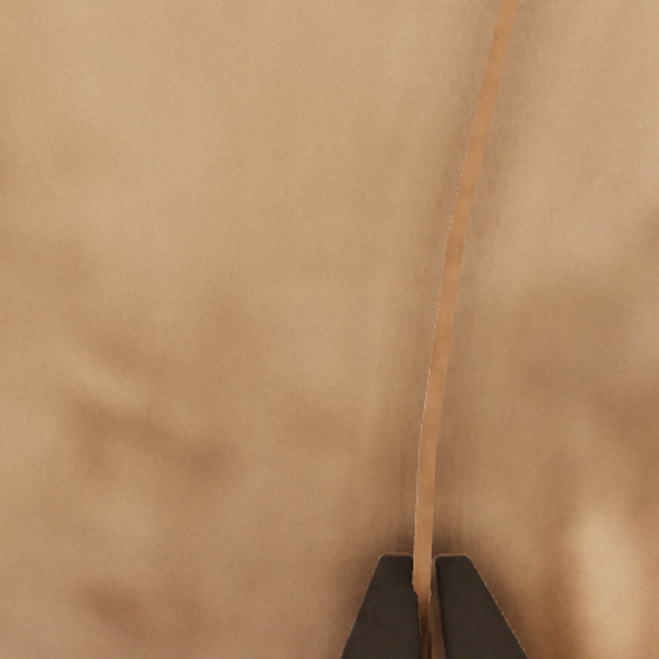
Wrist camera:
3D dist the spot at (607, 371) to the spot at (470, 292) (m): 0.020
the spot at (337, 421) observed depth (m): 0.104
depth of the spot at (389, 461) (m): 0.103
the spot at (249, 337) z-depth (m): 0.103
